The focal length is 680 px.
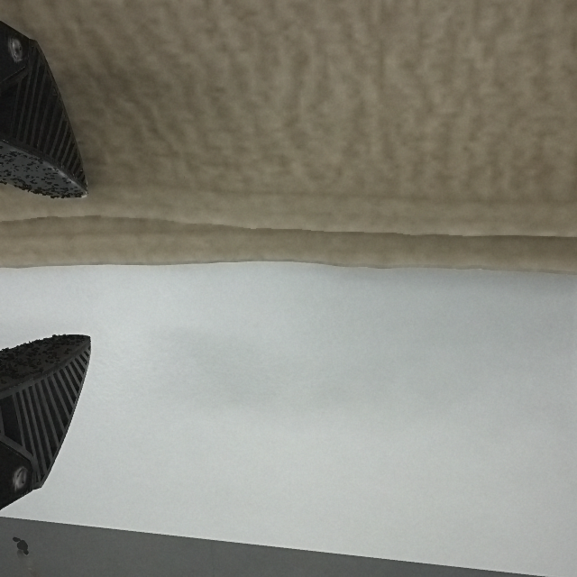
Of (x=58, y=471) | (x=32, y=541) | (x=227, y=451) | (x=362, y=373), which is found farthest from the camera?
(x=32, y=541)

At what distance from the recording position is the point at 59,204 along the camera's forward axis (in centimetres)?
20.4

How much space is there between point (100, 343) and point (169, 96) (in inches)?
4.01

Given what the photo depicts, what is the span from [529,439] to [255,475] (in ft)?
0.345

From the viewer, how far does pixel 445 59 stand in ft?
0.552

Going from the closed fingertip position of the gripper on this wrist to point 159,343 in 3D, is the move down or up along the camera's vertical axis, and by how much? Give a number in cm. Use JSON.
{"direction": "down", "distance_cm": 2.6}

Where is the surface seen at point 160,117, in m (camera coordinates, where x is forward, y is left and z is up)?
(0.184, 0.035, 0.046)

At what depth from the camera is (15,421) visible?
0.485ft

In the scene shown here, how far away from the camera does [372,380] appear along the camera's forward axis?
0.776 ft

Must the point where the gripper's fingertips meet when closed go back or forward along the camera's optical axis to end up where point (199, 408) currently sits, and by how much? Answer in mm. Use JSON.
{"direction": "forward", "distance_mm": 51}

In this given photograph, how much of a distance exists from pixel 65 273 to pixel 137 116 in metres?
0.068

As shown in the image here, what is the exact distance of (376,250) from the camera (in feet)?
0.665

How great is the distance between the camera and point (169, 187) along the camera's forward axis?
0.198 m

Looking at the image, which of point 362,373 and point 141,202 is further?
point 362,373

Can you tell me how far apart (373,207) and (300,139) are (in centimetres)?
2.8

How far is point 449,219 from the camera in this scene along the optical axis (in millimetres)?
188

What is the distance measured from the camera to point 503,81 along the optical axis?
6.67 inches

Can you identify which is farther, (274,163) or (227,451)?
(227,451)

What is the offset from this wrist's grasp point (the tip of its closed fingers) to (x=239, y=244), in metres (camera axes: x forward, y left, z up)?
(0.006, -0.049, 0.007)

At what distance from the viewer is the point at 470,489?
0.260m

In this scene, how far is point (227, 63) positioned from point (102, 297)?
97 millimetres

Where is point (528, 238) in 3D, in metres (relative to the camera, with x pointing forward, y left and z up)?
(0.194, -0.068, 0.014)

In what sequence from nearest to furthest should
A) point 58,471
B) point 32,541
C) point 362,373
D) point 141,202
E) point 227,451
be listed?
point 141,202, point 362,373, point 227,451, point 58,471, point 32,541

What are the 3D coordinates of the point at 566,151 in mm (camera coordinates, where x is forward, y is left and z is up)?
(175, -71, 35)

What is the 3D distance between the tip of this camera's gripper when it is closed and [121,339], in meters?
0.044

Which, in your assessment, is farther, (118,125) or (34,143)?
(118,125)

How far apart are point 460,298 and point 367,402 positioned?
0.054m
